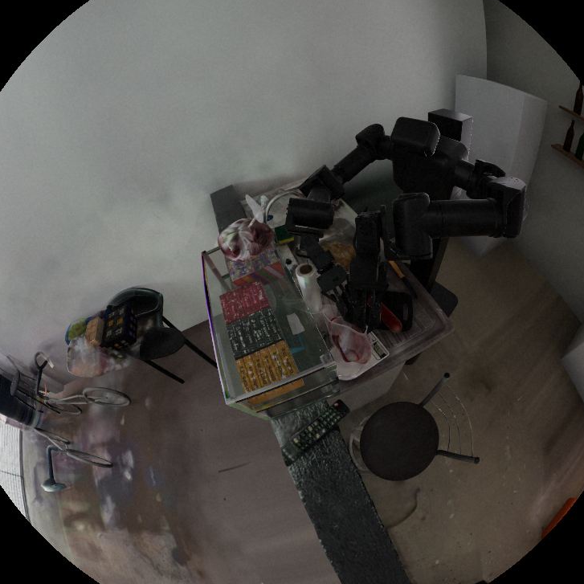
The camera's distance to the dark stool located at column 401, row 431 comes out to 791 millimetres.
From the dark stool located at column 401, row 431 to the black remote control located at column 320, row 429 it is 497 millimetres.
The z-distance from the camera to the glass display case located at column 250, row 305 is 515 millimetres.
